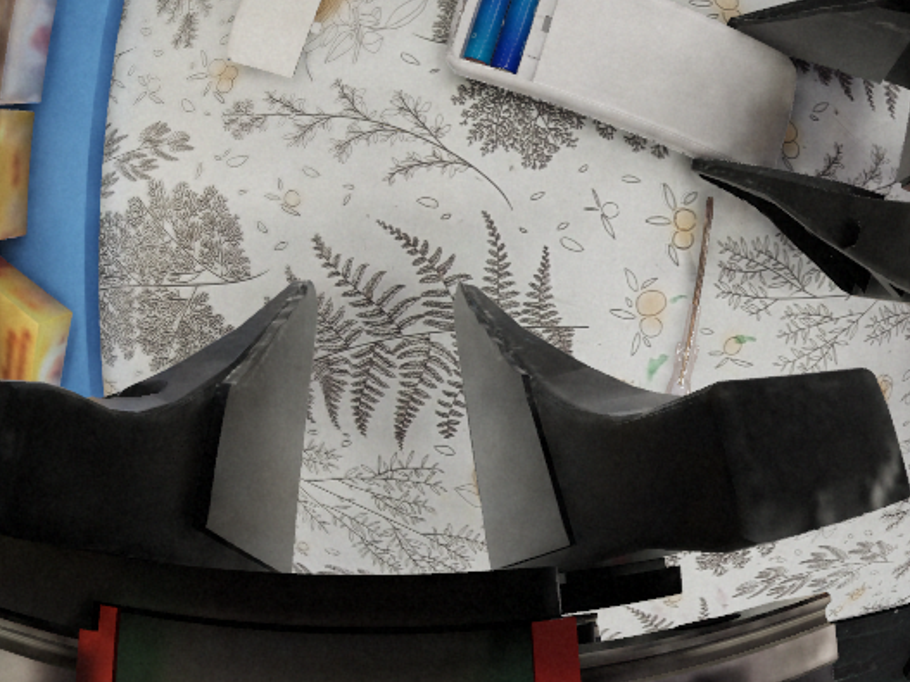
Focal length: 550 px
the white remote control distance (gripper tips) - 125 mm
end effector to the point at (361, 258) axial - 54 mm
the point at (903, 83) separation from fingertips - 206 mm
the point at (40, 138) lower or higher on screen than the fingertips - higher
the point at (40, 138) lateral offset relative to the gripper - 187 mm to the left
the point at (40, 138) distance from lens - 230 mm
